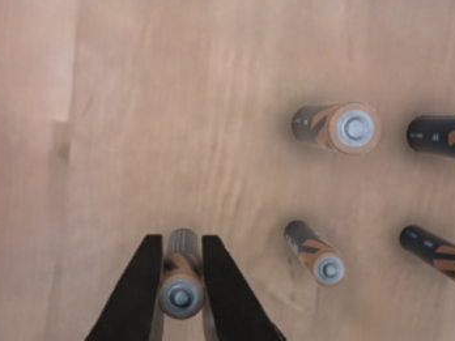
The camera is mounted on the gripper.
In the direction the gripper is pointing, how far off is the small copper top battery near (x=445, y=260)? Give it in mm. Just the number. 15
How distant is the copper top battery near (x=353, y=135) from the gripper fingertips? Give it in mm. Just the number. 53
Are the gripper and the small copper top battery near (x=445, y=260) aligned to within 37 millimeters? No
